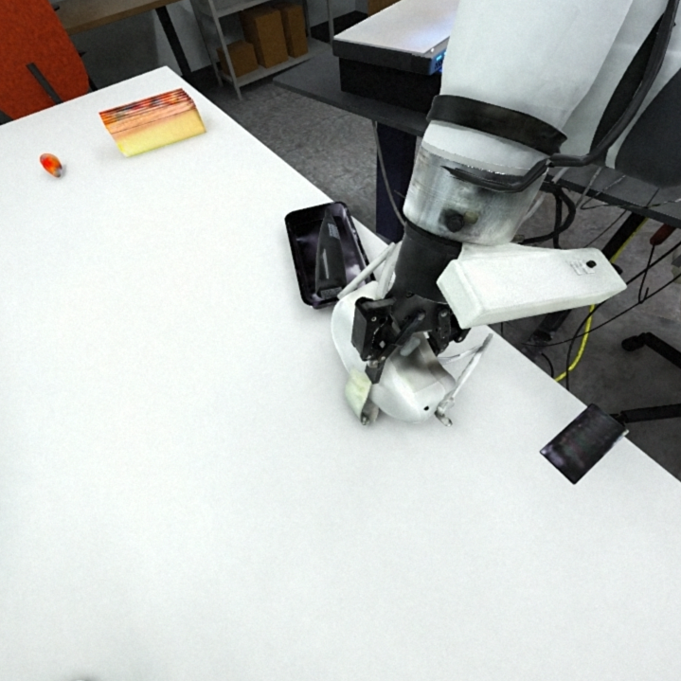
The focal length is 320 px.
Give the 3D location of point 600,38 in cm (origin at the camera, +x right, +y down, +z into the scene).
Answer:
(13.0, -15.0, 16.1)

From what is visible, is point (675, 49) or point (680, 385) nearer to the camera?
point (675, 49)

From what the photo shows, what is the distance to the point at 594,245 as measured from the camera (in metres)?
1.548

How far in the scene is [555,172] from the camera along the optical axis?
0.666 metres

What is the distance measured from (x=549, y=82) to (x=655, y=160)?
0.317ft

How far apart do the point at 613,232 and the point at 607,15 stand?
1914 mm

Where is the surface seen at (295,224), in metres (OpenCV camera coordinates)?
(-0.085, -0.225, 0.618)

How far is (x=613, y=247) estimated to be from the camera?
902mm

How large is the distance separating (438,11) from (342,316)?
100.4cm

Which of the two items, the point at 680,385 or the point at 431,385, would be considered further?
the point at 680,385

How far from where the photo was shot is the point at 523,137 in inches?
7.16

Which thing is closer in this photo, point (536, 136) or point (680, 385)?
point (536, 136)

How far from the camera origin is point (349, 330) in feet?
1.252

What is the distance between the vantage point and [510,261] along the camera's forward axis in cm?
19.9

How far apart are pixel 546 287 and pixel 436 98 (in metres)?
0.138

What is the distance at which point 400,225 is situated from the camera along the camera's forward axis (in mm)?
1476

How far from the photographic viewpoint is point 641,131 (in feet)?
0.646
